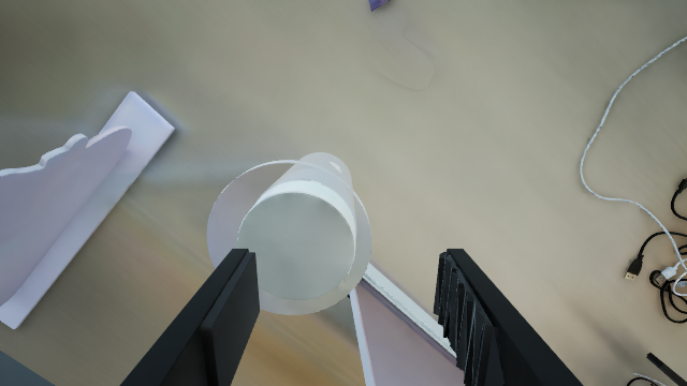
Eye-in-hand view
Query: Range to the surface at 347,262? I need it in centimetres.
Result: About 19.4 cm.
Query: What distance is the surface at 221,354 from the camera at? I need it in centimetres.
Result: About 9.4 cm.
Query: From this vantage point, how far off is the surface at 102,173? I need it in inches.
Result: About 19.3 in.
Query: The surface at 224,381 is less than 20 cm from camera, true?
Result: Yes.
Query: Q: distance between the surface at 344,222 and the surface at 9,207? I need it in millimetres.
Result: About 404 mm.
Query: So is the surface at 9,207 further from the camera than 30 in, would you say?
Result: No.
